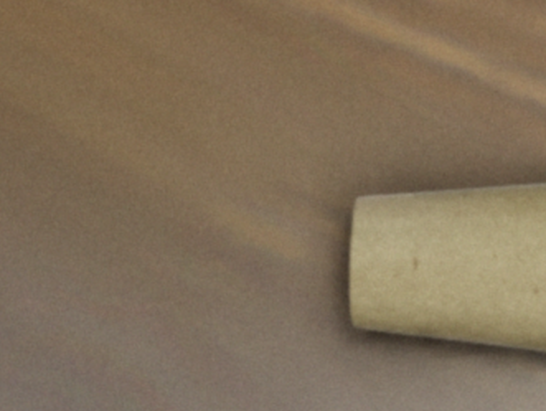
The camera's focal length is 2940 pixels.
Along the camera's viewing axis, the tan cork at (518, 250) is 0.34 m out.
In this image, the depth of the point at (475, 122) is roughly 0.37 m.
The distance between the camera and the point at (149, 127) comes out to 0.37 m.
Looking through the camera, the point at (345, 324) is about 0.36 m away.
